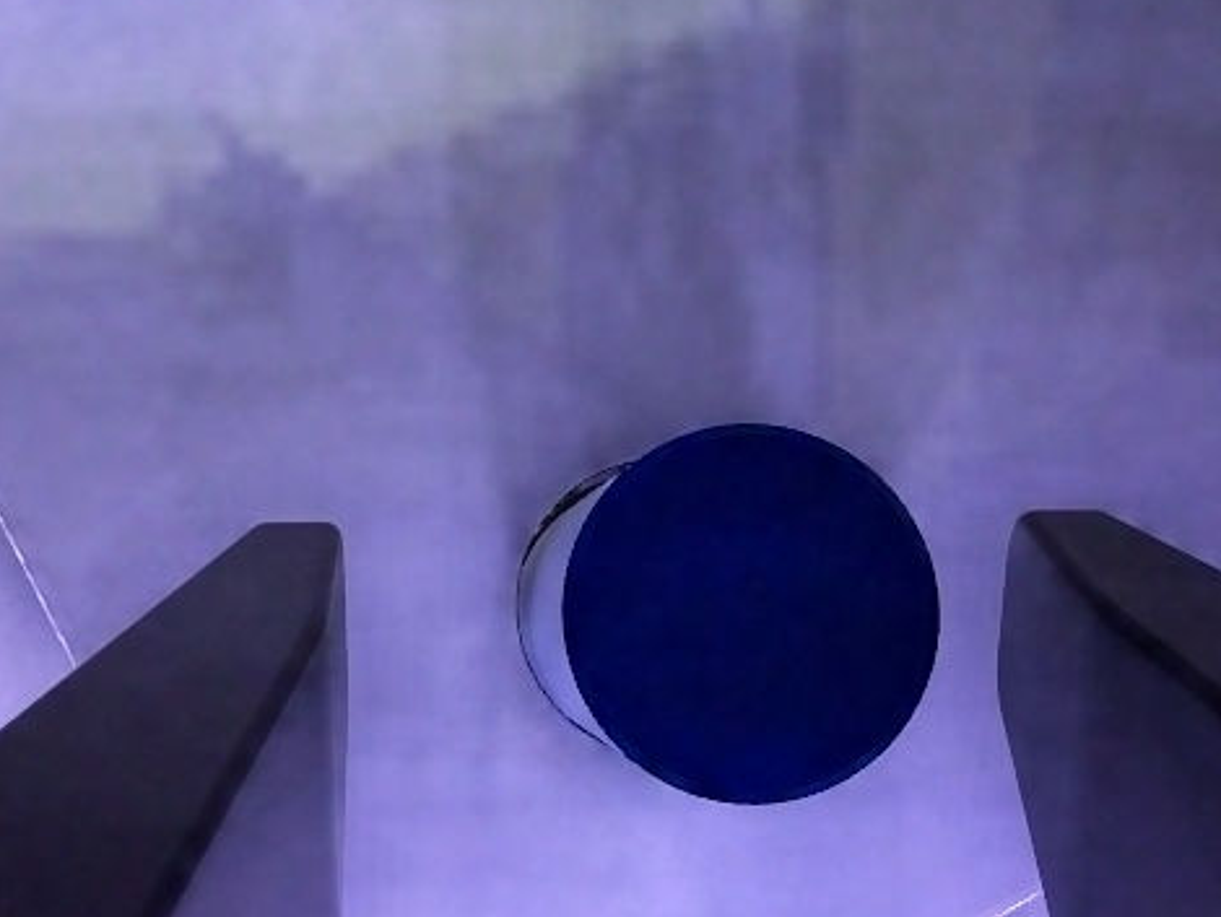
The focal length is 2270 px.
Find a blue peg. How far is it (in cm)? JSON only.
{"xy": [687, 590], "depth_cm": 9.5}
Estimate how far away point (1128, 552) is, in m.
0.100
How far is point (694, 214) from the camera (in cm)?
13.3
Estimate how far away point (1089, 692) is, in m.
0.095
